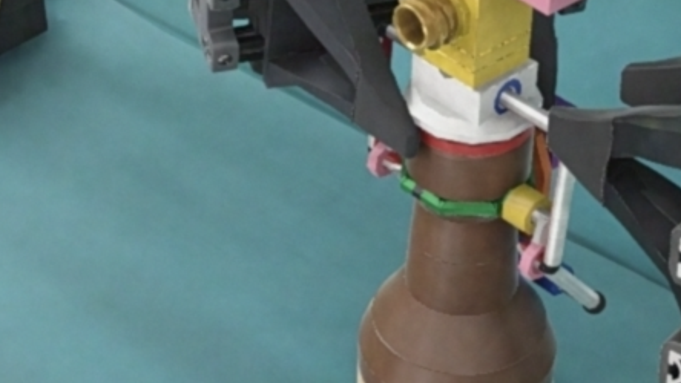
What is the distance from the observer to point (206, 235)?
784 millimetres

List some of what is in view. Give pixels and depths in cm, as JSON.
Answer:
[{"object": "stopper", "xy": [477, 112], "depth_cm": 54.0}, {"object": "yellow block", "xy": [485, 25], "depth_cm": 52.5}, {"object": "segmented rod", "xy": [557, 230], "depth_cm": 55.0}, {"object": "bottle", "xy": [453, 359], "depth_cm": 59.8}]

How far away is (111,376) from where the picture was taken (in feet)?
2.326

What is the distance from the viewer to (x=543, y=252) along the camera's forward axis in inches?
22.24

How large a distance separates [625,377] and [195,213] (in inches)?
8.77

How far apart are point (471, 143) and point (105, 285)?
26.7cm

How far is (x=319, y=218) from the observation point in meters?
0.794

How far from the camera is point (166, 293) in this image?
2.464 ft

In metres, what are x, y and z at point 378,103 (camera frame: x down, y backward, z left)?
(-0.030, -0.554, -0.013)

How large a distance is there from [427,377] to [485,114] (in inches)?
4.39

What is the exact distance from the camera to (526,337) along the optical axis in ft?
1.993

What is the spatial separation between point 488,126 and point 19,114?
38.6 centimetres

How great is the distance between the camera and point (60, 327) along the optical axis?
2.405 ft

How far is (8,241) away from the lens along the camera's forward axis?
2.559 feet

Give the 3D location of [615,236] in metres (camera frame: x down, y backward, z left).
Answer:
(0.022, -0.784, -0.131)
